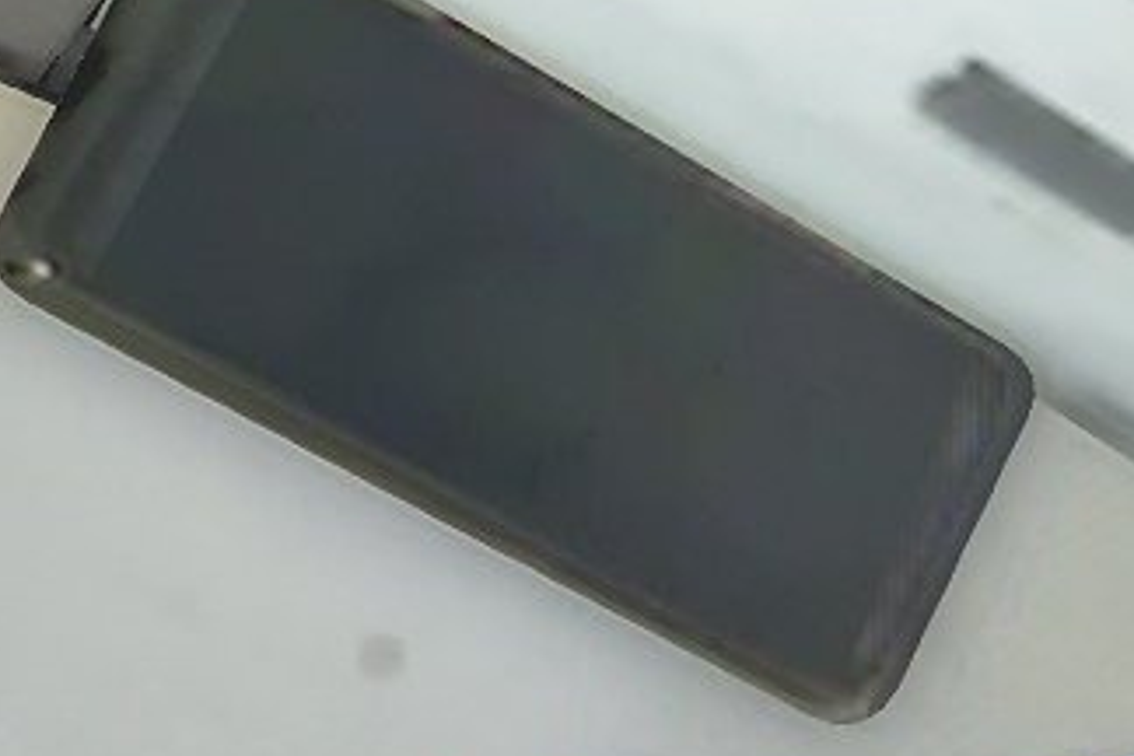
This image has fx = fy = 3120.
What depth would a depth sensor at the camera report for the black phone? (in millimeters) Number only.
562

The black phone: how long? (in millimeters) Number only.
176

